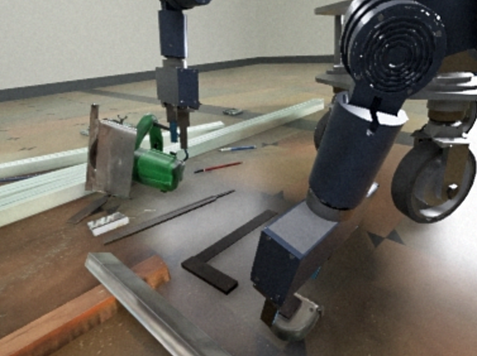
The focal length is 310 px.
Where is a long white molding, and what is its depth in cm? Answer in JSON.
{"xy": [6, 210], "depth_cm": 73.2}
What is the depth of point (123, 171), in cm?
79.0
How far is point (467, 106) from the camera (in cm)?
48.4
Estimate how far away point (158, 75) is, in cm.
70.0
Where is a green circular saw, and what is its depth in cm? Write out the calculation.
Location: (115, 162)
Opposite edges: (127, 197), (141, 117)
Size in pixels = √((141 - 127)² + (197 - 117)²) = 81 px
True size ≈ 22.4 cm
Depth = focal length · true size / size in pixels = 310 · 22.4 / 81 = 85.7 cm
